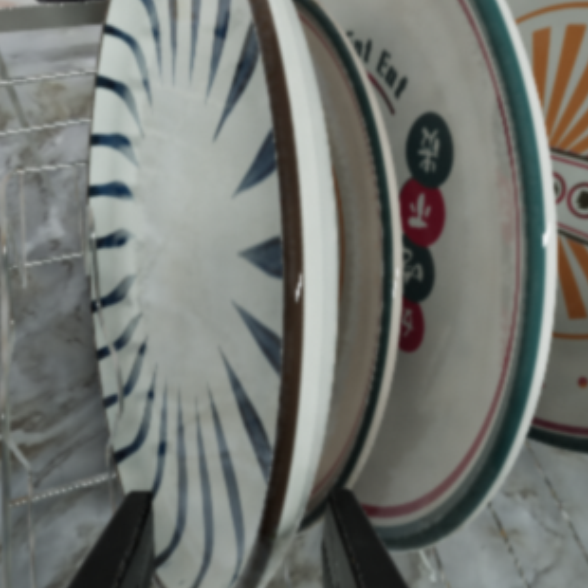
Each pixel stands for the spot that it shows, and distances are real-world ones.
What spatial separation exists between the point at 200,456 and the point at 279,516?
7.4 cm

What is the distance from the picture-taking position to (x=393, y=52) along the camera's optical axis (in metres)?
0.13

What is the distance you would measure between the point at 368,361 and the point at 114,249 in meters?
0.16

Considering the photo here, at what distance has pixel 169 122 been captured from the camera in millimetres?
153

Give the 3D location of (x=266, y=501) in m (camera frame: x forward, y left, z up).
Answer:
(0.082, 0.005, -0.031)

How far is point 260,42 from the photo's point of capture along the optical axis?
69 mm

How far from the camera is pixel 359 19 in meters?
0.14

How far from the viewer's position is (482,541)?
24.7 cm

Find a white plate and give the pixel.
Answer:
[188,327]

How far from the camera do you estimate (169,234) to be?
0.16 m

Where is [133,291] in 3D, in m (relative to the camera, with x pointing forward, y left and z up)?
(0.213, 0.074, 0.004)

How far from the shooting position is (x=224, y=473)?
133 mm

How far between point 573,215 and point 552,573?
16.3 centimetres

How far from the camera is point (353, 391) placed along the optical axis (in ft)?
0.41
